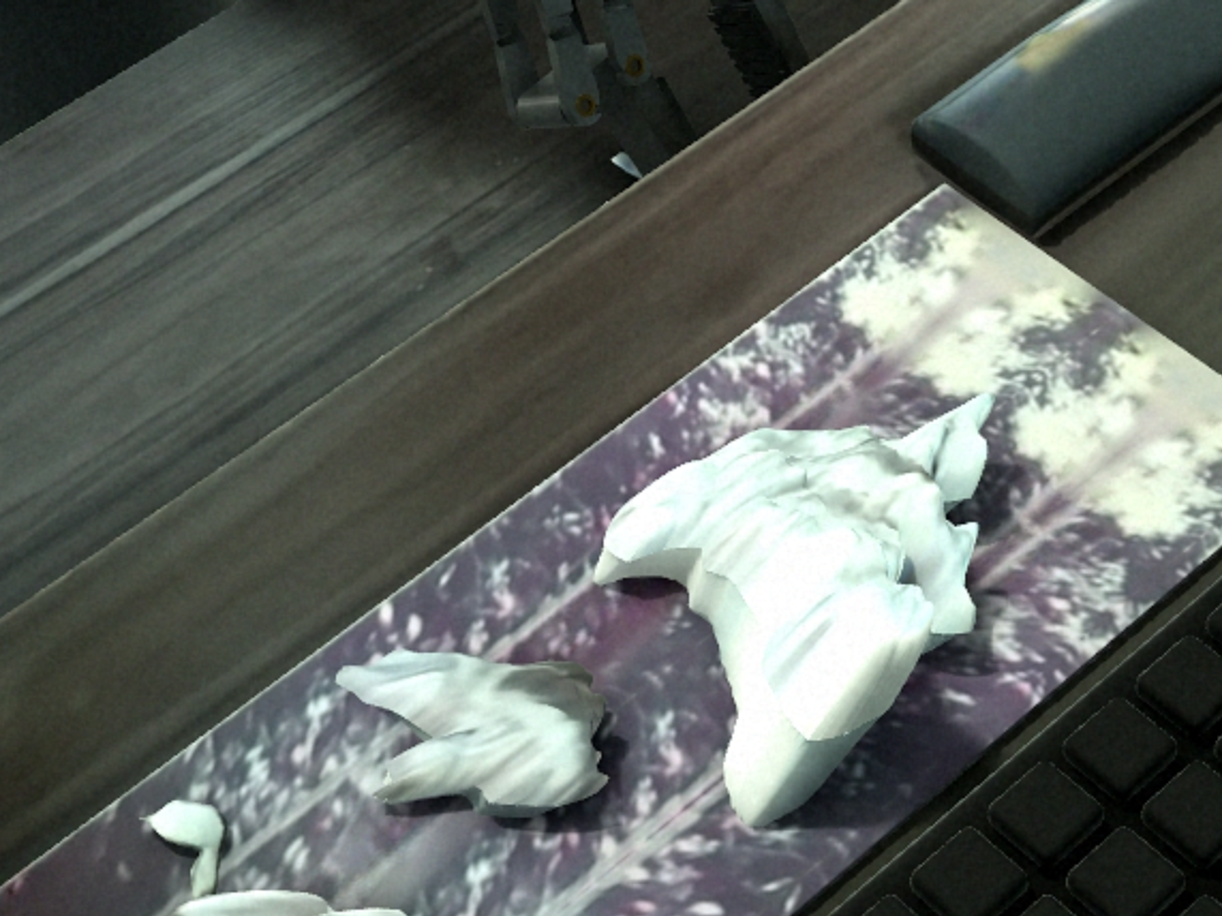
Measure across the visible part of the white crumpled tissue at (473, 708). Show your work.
Real size ≈ 3.0 cm
Endpoints: (467, 797), (478, 657)
Size in the image = √((478 − 467)² + (797 − 657)²) = 140 px
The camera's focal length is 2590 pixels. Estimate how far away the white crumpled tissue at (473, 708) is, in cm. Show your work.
Depth = focal length × real size ÷ size in the image = 2590 × 3.0 ÷ 140 = 55.5 cm
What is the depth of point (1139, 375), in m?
0.591
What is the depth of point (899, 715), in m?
0.538
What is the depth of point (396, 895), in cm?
52.0
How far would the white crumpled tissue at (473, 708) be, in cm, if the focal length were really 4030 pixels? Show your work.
Depth = focal length × real size ÷ size in the image = 4030 × 3.0 ÷ 140 = 86.4 cm
